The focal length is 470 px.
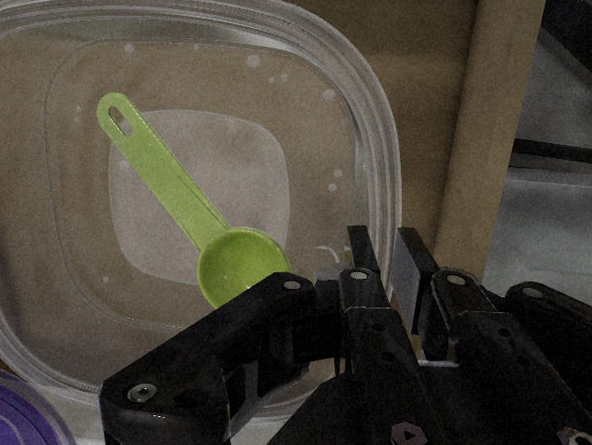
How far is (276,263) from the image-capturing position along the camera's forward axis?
0.21 m

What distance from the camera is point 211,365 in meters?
0.09

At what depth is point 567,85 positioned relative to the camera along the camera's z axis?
0.98m

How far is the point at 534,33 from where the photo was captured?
24.4 centimetres

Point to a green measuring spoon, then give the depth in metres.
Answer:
[228,251], 0.215 metres

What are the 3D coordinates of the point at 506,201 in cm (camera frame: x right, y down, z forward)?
(34.5, -3.5, 76.7)

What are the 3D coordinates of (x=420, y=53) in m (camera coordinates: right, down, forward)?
(0.095, -0.129, 0.355)

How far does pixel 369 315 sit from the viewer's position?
0.10m

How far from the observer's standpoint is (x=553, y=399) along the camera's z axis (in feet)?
0.26

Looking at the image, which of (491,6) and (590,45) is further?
(590,45)

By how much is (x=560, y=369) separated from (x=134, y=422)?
0.10 m

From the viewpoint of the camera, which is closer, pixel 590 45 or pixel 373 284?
pixel 373 284

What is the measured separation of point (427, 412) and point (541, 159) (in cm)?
112.3

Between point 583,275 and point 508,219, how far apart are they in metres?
0.17

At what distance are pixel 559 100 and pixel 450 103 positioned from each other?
79.1cm

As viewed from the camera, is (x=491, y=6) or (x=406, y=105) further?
(x=406, y=105)

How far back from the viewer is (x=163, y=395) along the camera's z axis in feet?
0.27

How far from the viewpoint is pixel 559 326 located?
0.362 feet
